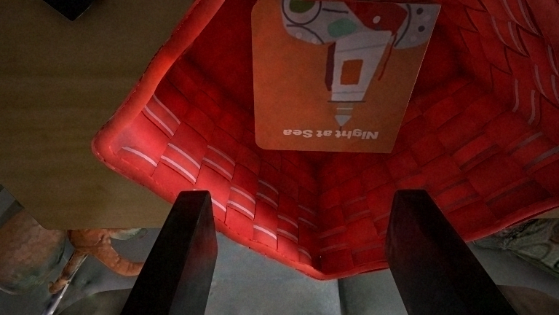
Of pixel (204, 64) and pixel (512, 74), which lies nearer to the camera?
=> pixel (512, 74)
Find the depth of pixel (513, 149).
=> approximately 128 mm
Compare pixel (181, 217) with pixel (482, 200): which one is closer to the camera?
=> pixel (181, 217)
What's the distance to pixel (276, 112) from the camera position?
=> approximately 144 mm
